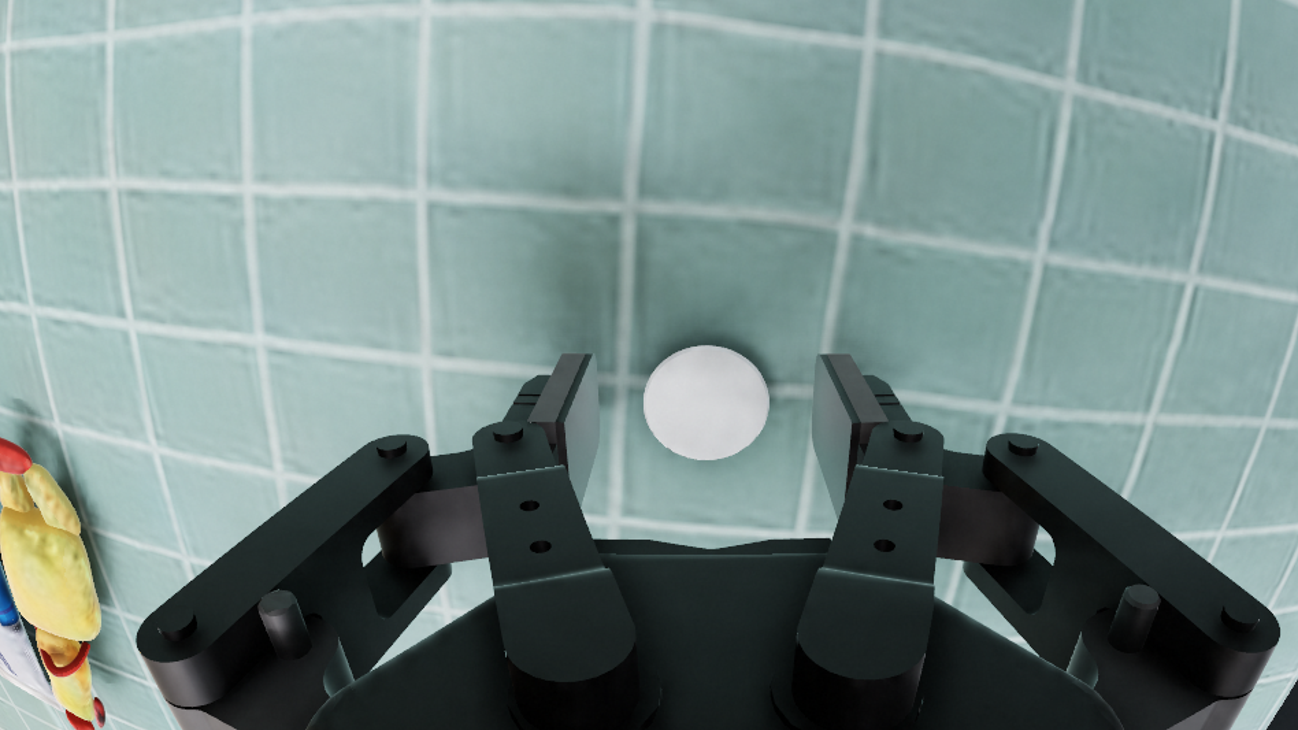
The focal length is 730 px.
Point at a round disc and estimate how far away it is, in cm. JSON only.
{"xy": [689, 395], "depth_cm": 16.3}
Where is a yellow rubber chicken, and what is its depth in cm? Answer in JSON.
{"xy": [47, 540], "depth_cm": 16.1}
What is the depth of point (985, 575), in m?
0.111
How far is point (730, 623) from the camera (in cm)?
7.5
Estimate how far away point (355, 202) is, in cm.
15.2
